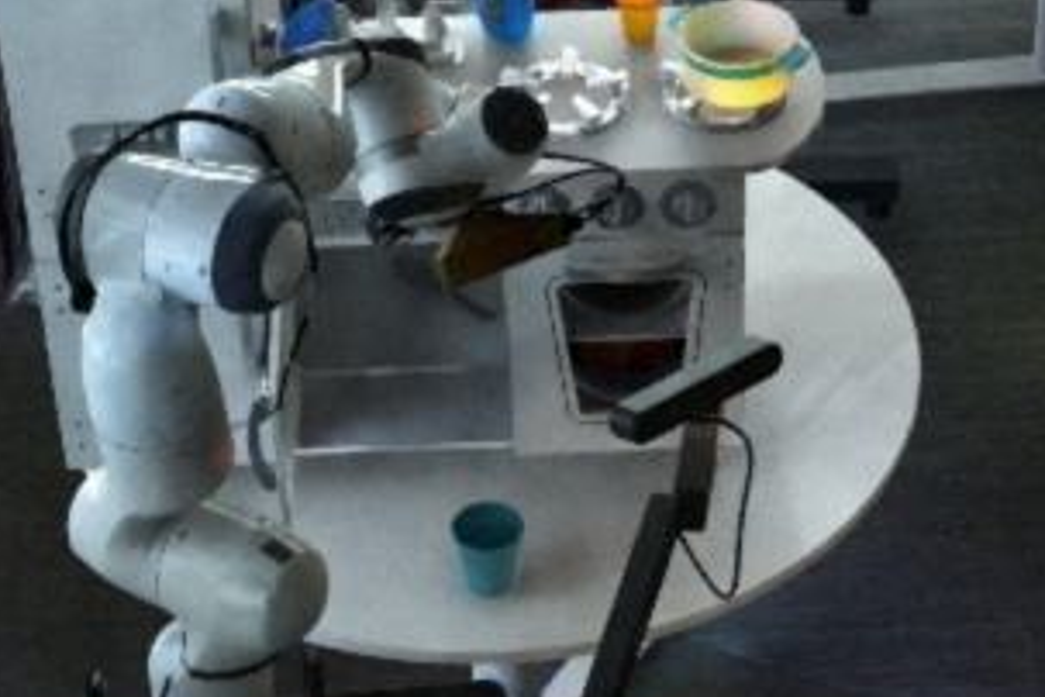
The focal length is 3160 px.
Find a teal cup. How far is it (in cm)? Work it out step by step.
Pixel: (498, 540)
Endpoints: (488, 500), (488, 596)
Span in pixels = 596 - 500 = 96 px
Real span ~ 10.4 cm
Distance from the camera = focal length * real span / span in pixels = 3160 * 10.4 / 96 = 342.3 cm
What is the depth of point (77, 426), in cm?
347.5
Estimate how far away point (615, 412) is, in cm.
255.5
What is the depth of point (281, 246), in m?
2.52
